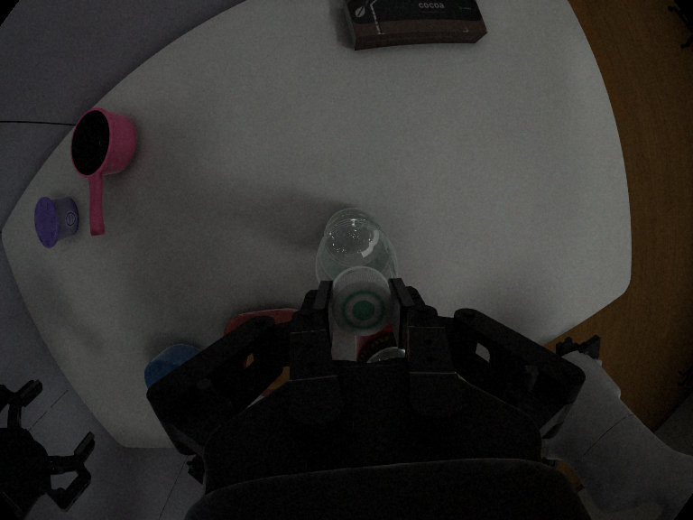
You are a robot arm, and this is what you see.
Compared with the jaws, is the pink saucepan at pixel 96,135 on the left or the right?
left
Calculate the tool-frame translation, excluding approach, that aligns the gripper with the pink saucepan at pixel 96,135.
left: 0.351 metres, then up: 0.150 metres
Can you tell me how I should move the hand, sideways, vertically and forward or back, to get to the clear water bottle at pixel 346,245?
left: 0.008 metres, then up: 0.024 metres, then forward: 0.025 metres
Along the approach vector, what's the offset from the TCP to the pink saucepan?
0.157 metres
